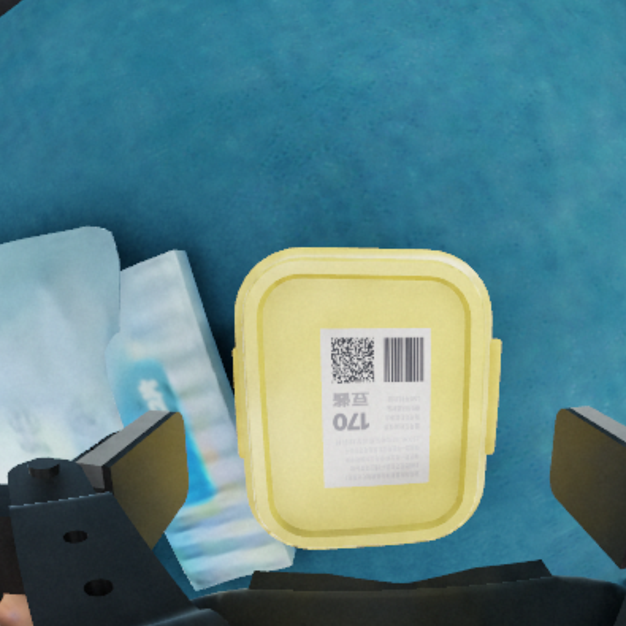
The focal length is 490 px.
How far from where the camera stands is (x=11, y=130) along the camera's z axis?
203mm

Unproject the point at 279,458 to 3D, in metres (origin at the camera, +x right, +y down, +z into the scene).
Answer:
(-0.010, 0.045, 0.147)

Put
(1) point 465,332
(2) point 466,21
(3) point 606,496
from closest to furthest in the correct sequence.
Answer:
(3) point 606,496
(1) point 465,332
(2) point 466,21

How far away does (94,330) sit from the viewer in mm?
190

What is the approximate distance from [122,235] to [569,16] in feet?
0.747

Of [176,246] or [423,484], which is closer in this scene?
[423,484]

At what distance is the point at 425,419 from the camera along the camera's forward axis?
142 millimetres

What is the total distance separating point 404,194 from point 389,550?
6.17 inches

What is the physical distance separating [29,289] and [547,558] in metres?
0.266

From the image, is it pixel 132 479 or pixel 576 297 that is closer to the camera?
pixel 132 479

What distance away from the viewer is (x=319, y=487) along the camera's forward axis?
0.146m

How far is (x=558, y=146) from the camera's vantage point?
7.25 inches

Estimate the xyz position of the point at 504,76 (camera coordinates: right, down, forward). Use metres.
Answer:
(0.082, -0.101, 0.183)

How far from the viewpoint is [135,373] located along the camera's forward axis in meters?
0.191

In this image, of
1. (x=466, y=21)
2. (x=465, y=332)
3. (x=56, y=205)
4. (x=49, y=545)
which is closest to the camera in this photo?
(x=49, y=545)

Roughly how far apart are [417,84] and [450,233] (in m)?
0.065

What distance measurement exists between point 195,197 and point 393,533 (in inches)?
5.87

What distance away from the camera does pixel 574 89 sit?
0.181 m

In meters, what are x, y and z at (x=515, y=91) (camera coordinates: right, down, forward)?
(0.086, -0.095, 0.184)

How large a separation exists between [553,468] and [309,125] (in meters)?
0.156

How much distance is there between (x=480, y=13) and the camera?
0.595ft

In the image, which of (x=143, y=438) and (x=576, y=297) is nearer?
(x=143, y=438)

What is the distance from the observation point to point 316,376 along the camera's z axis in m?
0.143
